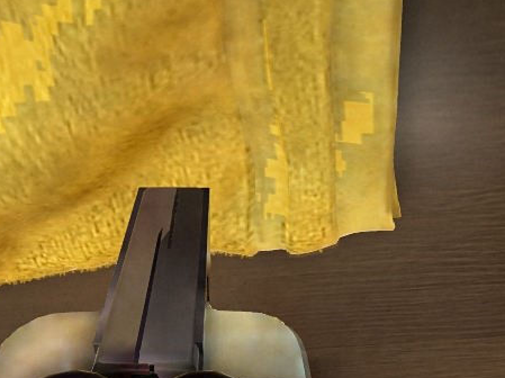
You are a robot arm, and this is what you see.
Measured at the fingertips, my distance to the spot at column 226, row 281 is 10.4 centimetres.
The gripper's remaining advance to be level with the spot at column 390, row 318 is 6.6 centimetres.
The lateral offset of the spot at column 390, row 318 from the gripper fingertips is 8.6 centimetres right.
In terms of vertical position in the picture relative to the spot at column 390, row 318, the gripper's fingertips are further up.
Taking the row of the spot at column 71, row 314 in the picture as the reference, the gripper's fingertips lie above it.
